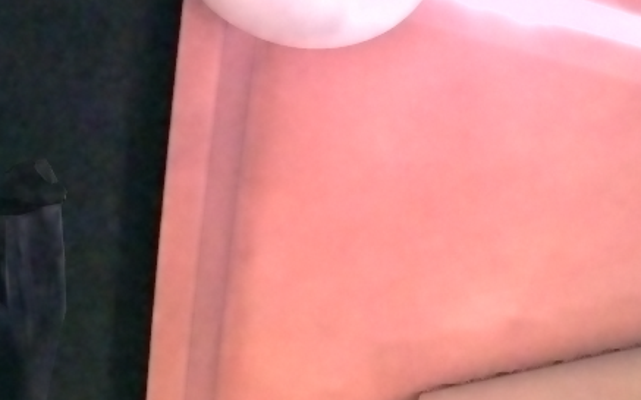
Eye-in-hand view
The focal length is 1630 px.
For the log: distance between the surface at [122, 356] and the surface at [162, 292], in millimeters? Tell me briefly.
The straight-line distance between the surface at [122, 356] and the surface at [162, 292] is 29 mm.
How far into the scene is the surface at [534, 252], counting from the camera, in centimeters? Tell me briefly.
Seen from the camera, the surface at [534, 252] lies at a depth of 26.5 cm.
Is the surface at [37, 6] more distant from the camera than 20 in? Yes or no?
no
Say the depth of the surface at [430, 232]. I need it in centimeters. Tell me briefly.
Measured from the camera, the surface at [430, 232] is 26.2 cm away.
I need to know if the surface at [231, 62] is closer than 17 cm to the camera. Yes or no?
no
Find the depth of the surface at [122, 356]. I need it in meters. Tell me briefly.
The surface at [122, 356] sits 0.277 m from the camera.
